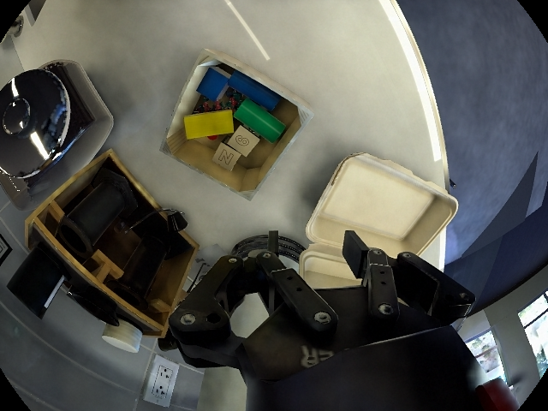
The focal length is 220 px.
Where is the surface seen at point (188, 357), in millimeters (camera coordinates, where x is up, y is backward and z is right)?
(-62, -70, -35)

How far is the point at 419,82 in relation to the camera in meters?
0.212

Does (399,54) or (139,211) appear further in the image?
(139,211)

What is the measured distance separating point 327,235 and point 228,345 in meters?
0.281

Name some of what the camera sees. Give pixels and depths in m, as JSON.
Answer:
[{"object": "black cylinder", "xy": [102, 212], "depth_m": 0.264}, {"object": "yellow block", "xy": [218, 127], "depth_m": 0.240}, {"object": "green round wooden block", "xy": [272, 126], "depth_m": 0.235}]

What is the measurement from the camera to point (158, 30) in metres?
0.194

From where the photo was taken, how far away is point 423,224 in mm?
330

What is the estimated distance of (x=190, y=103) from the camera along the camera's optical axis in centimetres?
23.1

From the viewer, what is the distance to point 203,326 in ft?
0.219

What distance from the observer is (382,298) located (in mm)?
75

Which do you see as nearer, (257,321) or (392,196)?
(257,321)

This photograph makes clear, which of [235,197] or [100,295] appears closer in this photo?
[100,295]

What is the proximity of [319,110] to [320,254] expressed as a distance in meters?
0.202

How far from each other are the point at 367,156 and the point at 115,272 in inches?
14.41

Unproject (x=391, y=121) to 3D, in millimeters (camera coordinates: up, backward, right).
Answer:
(113, -250, 158)

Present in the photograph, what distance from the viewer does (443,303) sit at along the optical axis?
71 millimetres

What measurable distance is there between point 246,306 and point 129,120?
1.074 ft

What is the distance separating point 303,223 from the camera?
1.197 ft
